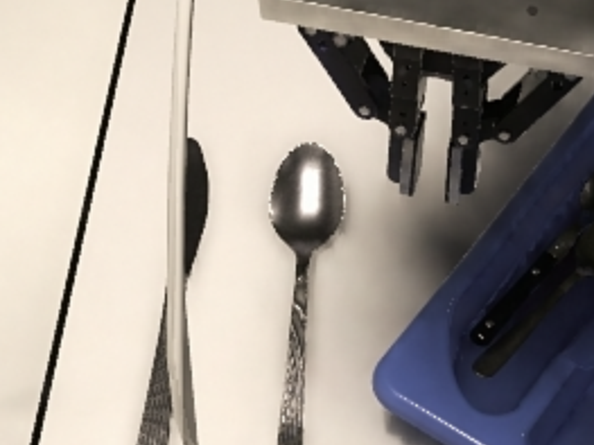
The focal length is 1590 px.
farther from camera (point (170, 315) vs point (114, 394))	Point (114, 394).
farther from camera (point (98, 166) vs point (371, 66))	Point (98, 166).
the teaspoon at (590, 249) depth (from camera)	86.1cm.
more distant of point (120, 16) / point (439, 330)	Point (120, 16).
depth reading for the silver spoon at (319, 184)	88.4cm.
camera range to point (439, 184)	89.4cm.
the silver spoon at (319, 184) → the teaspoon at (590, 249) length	15.3cm.
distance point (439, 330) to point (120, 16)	31.6cm.
